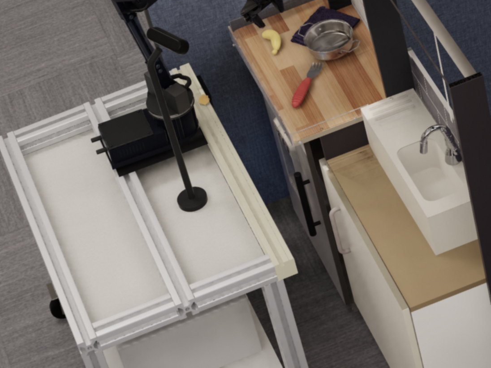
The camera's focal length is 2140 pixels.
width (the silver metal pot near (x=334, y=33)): 0.11 m
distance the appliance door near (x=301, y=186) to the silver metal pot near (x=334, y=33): 0.33 m
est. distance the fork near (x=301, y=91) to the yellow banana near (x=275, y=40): 0.18 m
